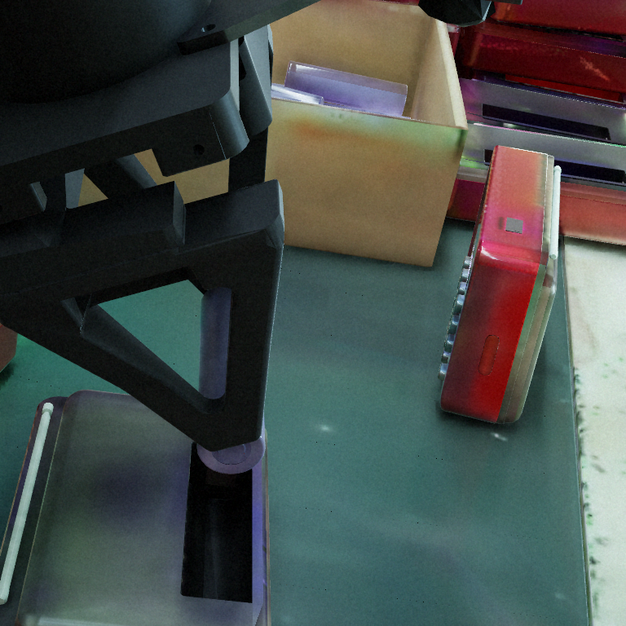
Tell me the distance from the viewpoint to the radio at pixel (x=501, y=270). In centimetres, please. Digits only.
47.3
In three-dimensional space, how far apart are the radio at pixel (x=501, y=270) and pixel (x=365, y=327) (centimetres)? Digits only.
9.8
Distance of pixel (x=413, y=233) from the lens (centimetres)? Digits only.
60.9
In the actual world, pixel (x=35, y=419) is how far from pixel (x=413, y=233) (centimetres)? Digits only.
24.7
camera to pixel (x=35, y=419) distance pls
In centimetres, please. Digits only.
40.9
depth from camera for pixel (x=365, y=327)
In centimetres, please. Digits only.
55.8
